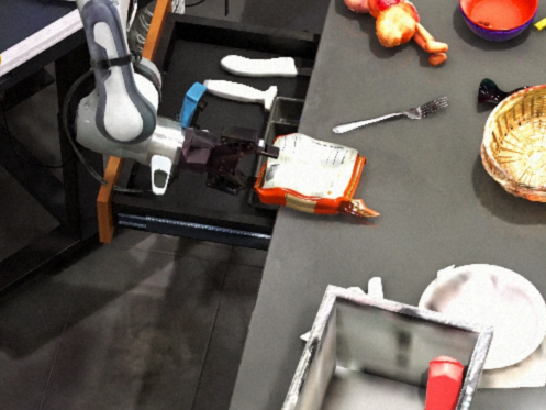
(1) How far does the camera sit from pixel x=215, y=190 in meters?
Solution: 4.66
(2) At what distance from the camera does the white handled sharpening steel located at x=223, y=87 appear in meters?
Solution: 4.78
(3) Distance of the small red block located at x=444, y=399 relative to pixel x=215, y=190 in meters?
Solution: 0.70
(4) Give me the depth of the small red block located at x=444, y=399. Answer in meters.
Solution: 4.15
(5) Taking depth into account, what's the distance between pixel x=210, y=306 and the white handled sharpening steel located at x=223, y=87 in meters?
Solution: 0.83
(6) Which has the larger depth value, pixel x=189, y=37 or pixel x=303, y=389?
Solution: pixel x=189, y=37
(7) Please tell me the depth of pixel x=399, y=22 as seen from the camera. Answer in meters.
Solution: 4.67
